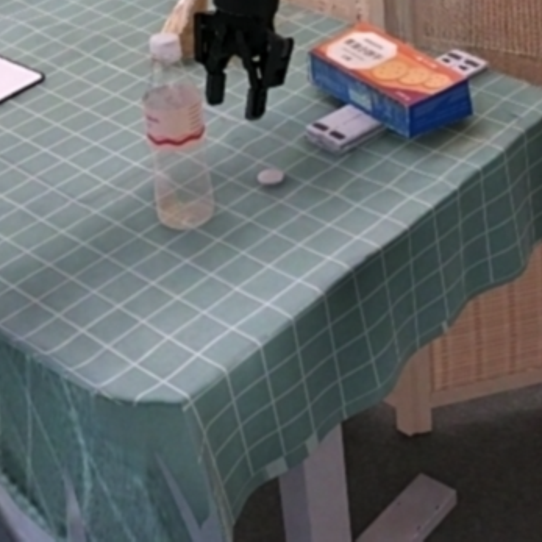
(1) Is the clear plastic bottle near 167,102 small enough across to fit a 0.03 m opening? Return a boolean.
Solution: False
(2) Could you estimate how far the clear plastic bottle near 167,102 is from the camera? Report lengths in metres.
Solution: Approx. 1.46 m.
